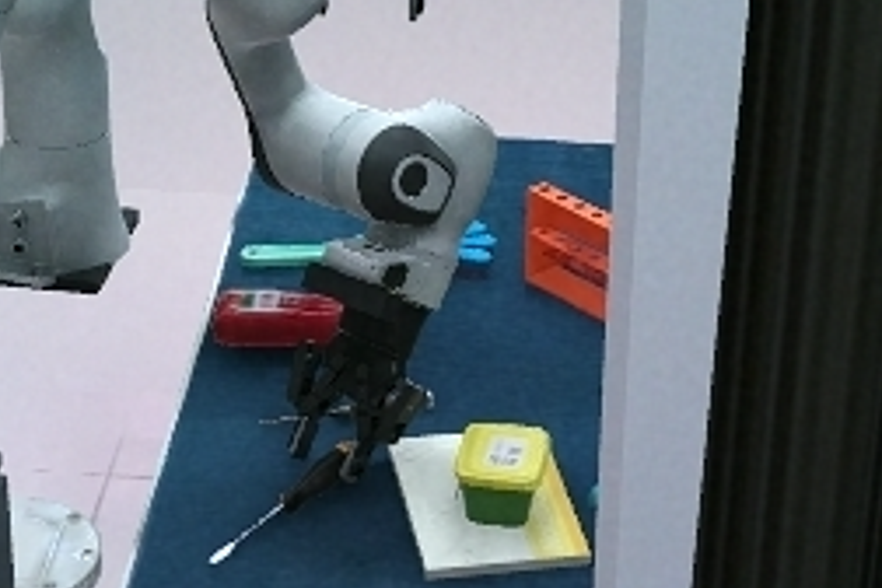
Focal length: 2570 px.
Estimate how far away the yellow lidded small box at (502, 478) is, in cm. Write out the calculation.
Real size ≈ 9.8 cm
Edge pixels: (502, 423), (502, 527)
Apparent size = 527 − 423 = 104 px
Depth = focal length × real size ÷ apparent size = 2570 × 9.8 ÷ 104 = 242.2 cm
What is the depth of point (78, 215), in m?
2.67
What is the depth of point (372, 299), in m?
2.25
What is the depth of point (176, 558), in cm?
225.2
